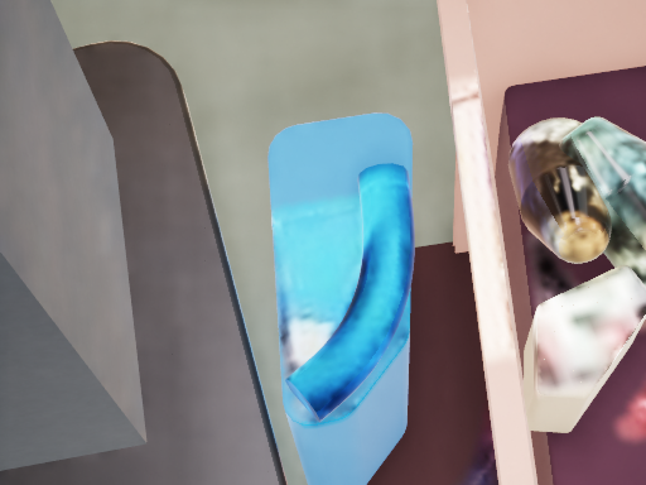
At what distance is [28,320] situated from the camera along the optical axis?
335mm

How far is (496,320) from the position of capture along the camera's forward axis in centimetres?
55.3

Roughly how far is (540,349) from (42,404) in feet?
0.91

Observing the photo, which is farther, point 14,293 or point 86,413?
point 86,413

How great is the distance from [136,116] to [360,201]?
0.576 ft

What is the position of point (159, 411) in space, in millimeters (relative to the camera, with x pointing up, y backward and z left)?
(-98, -685, 95)

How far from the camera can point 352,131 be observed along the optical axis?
713 millimetres

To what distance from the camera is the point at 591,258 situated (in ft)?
1.98

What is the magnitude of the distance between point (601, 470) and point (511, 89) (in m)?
0.24

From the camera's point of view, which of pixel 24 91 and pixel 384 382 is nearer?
pixel 24 91

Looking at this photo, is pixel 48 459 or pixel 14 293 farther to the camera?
pixel 48 459

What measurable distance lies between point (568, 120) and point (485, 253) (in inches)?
4.69

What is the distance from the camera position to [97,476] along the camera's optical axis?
672mm

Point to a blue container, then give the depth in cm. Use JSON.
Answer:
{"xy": [346, 382], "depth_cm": 62.8}

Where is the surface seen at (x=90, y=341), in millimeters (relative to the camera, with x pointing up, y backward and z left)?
(-33, -388, 77)

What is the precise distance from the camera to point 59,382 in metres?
0.39

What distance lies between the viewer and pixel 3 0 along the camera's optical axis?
1.146ft

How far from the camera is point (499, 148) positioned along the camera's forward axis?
776mm
